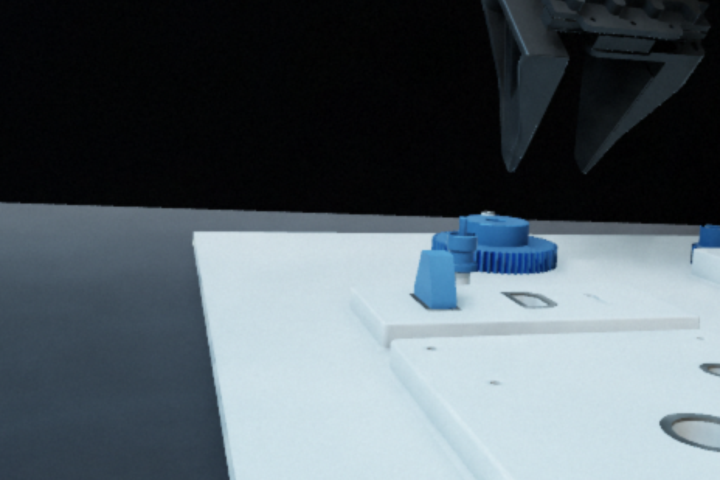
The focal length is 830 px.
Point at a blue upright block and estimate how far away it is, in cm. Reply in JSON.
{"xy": [435, 267], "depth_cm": 28.4}
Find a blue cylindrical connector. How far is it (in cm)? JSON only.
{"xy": [466, 247], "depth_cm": 33.5}
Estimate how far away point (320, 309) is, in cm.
30.4
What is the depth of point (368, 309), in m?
0.28
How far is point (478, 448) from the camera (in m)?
0.17
